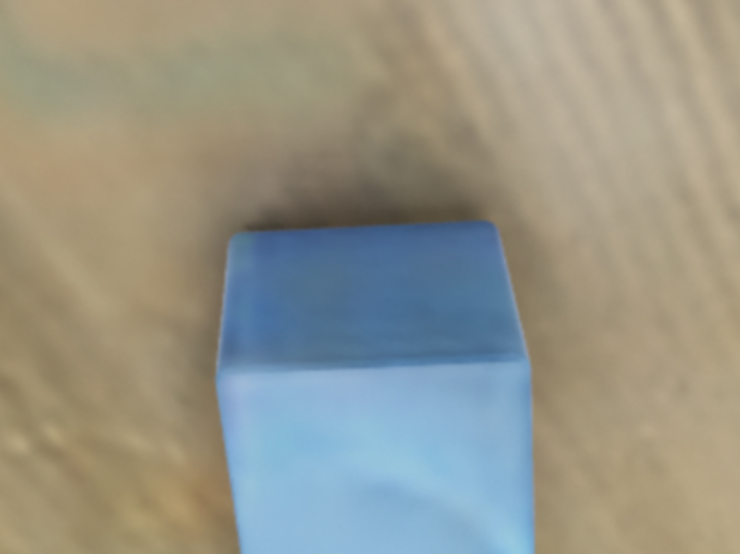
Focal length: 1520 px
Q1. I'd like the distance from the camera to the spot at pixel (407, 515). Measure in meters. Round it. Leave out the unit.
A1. 0.15

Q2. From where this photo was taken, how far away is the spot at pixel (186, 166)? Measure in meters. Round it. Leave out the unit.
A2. 0.16

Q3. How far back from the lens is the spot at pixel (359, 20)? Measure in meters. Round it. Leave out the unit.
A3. 0.15

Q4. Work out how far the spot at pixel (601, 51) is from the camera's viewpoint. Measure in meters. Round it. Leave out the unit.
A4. 0.16

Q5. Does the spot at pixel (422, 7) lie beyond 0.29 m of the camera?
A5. No

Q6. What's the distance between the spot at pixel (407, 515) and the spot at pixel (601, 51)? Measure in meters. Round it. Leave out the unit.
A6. 0.05

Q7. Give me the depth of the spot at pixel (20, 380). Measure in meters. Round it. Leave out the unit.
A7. 0.17

